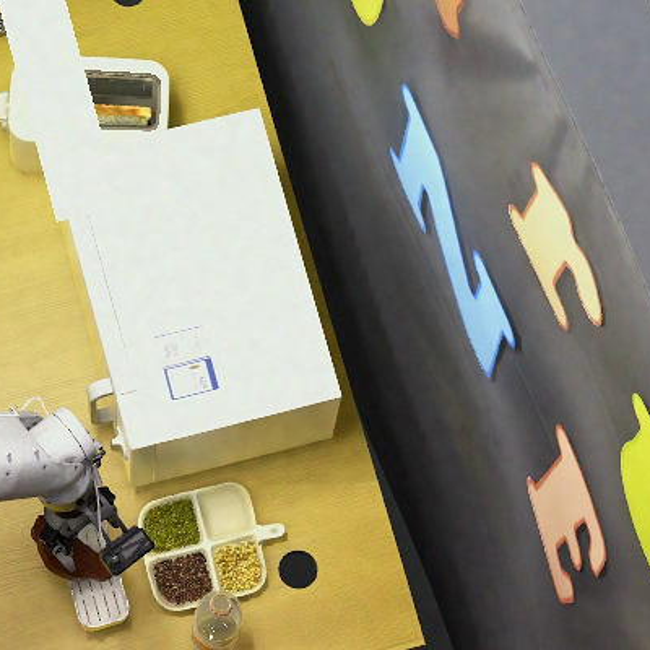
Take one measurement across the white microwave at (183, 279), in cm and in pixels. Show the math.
True size ≈ 46.9 cm
Edges: (146, 134), (230, 462)
Apparent size = √((230 − 146)² + (462 − 134)²) = 339 px
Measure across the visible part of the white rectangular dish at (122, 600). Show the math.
True size ≈ 7.2 cm
Edges: (74, 607), (125, 594)
Apparent size = √((125 − 74)² + (607 − 594)²) = 53 px
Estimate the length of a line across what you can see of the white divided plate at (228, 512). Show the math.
True size ≈ 20.0 cm
Edges: (144, 560), (284, 526)
Apparent size = √((284 − 144)² + (560 − 526)²) = 144 px
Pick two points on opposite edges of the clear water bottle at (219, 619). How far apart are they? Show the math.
True size ≈ 6.6 cm
Edges: (193, 619), (242, 619)
Apparent size = 242 − 193 = 49 px
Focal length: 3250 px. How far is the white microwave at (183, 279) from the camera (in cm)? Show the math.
Distance from the camera = focal length × true size / apparent size = 3250 × 46.9 / 339 = 449.6 cm
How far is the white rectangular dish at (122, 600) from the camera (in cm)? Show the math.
Distance from the camera = focal length × true size / apparent size = 3250 × 7.2 / 53 = 441.5 cm
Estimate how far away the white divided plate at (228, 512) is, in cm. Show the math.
Distance from the camera = focal length × true size / apparent size = 3250 × 20.0 / 144 = 451.4 cm
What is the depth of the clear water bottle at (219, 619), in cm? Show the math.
Distance from the camera = focal length × true size / apparent size = 3250 × 6.6 / 49 = 437.8 cm
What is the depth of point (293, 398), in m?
4.365
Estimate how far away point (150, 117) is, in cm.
452.7
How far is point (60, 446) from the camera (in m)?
4.141
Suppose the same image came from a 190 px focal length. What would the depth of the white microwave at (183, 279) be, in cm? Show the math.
Distance from the camera = focal length × true size / apparent size = 190 × 46.9 / 339 = 26.3 cm
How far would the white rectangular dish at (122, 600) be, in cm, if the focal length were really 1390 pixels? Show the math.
Distance from the camera = focal length × true size / apparent size = 1390 × 7.2 / 53 = 188.8 cm
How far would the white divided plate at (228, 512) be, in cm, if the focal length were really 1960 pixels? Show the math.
Distance from the camera = focal length × true size / apparent size = 1960 × 20.0 / 144 = 272.2 cm
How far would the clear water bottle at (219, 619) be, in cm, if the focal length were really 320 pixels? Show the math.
Distance from the camera = focal length × true size / apparent size = 320 × 6.6 / 49 = 43.1 cm
